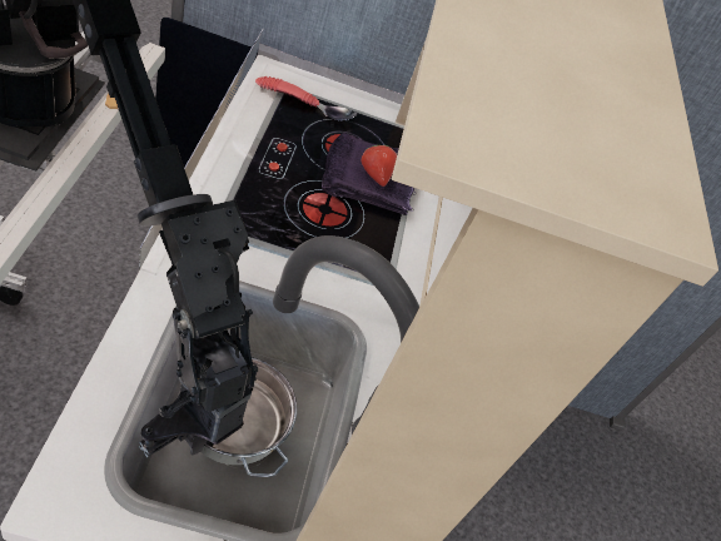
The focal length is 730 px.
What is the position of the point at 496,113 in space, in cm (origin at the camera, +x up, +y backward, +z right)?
(5.7, -26.1, 4.9)

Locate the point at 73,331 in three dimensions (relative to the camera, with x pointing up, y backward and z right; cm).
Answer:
(-11.1, -137.6, -52.6)

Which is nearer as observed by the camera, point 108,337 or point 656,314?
point 108,337

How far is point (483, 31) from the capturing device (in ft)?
0.972

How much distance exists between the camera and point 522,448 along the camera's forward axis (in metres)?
0.358

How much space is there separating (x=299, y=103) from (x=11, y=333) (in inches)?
29.71

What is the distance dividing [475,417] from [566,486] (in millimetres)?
1195

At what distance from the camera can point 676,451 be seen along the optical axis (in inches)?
61.23

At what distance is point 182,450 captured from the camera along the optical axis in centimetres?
67.5

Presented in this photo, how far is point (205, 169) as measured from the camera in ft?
2.688

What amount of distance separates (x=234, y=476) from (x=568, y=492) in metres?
0.949

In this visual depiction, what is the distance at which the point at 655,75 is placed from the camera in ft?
1.027

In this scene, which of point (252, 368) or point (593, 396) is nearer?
point (252, 368)

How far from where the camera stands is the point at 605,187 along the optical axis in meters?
0.250

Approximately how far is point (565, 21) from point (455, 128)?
11.3 centimetres

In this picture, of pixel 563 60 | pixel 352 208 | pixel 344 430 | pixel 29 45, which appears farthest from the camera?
pixel 352 208

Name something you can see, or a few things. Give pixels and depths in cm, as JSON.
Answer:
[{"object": "spoon", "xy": [307, 98], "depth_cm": 92.3}, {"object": "tap spout", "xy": [404, 304], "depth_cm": 53.3}, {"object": "red toy", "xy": [379, 163], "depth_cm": 83.4}]

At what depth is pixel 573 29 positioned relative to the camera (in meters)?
0.320
